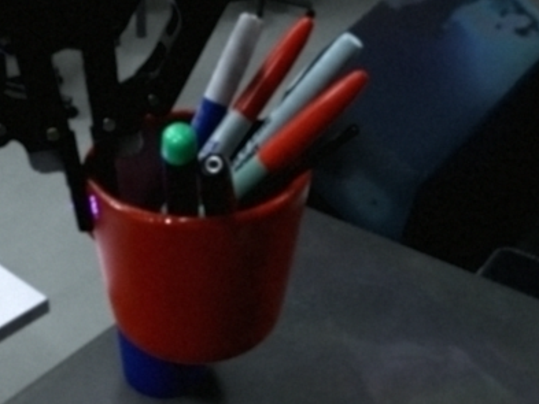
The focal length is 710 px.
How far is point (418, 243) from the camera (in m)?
1.38
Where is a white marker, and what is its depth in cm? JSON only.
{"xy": [226, 80], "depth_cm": 31.0}
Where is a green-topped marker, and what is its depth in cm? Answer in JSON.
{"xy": [184, 180], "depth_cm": 23.5}
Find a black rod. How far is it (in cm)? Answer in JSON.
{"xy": [329, 147], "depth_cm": 24.3}
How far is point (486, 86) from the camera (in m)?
1.33
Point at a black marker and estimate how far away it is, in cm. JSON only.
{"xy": [217, 180], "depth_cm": 22.9}
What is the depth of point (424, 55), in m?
1.36
